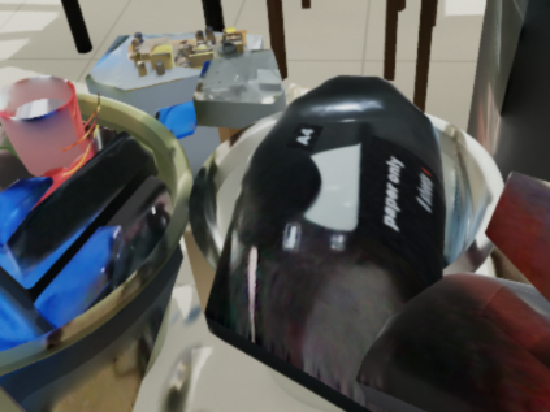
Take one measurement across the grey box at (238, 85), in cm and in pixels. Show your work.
Real size ≈ 11.0 cm
Opposite edges: (196, 85), (284, 85)
Size in the image = 284 - 196 = 88 px
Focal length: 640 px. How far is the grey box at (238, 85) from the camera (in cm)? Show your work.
Depth = focal length · real size / size in the image = 640 · 11.0 / 88 = 80.0 cm
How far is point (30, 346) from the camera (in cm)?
57.0
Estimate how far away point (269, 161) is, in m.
0.61
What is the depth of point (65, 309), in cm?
61.1
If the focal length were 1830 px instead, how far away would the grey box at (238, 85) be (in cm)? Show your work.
Depth = focal length · real size / size in the image = 1830 · 11.0 / 88 = 228.8 cm
